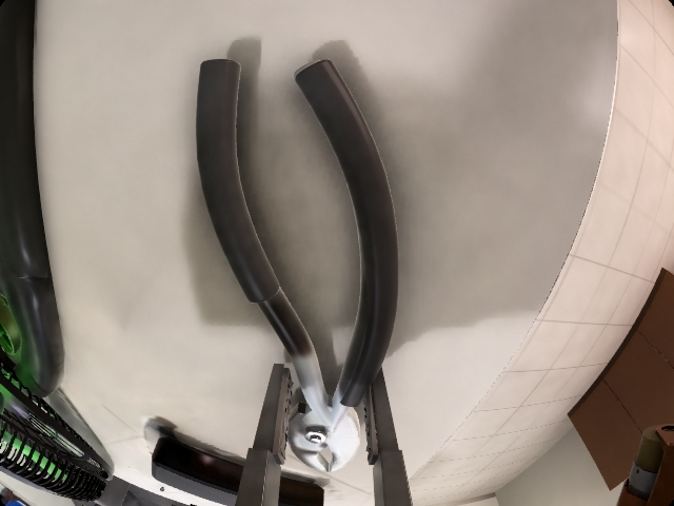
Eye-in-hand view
how much further back is the black flat case at column 197, row 471 compared to the pliers at column 320, row 415
No need to be exact. Spell it out. Three centimetres.
how much further back is the fan guard at column 81, row 444 compared to the spot at pixel column 316, row 359
No need to be exact. Spell it out. Six centimetres.
how much further back is the round fan grille at column 105, row 481 compared to the spot at pixel column 53, row 319
No need to be exact. Spell it out. Eight centimetres.
how much further back is the spot at pixel column 30, row 327 compared to the spot at pixel column 328, row 123
No need to be exact. Spell it out. Four centimetres.
The spot at pixel column 278, row 400 — depth? No need to be exact. Spell it out. Ten centimetres.
camera to the spot at pixel column 370, row 169 distance pls
No need to be exact. Spell it out. Seven centimetres.
